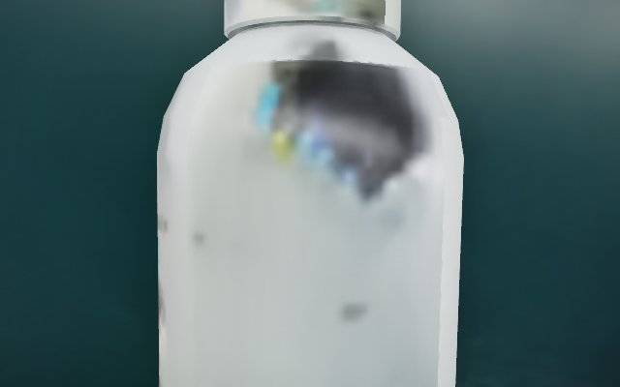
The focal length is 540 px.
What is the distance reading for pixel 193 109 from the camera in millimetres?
70

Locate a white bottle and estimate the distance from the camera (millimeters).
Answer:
[338, 142], 64 millimeters

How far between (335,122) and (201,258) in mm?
24

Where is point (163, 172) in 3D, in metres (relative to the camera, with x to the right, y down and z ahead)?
(-0.020, -0.003, 0.075)

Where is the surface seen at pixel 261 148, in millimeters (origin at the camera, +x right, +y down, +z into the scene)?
(-6, -5, 64)

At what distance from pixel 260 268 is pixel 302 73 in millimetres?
24

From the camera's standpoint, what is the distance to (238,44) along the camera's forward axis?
0.241ft

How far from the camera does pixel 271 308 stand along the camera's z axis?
0.065 meters

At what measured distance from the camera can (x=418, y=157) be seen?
68 millimetres

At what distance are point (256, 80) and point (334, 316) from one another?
3.0cm

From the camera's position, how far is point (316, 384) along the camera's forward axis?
0.066 m

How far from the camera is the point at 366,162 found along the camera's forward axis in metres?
0.064

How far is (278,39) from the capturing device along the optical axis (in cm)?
7.1

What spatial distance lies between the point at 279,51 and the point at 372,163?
1.9cm

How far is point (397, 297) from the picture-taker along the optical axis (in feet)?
0.222
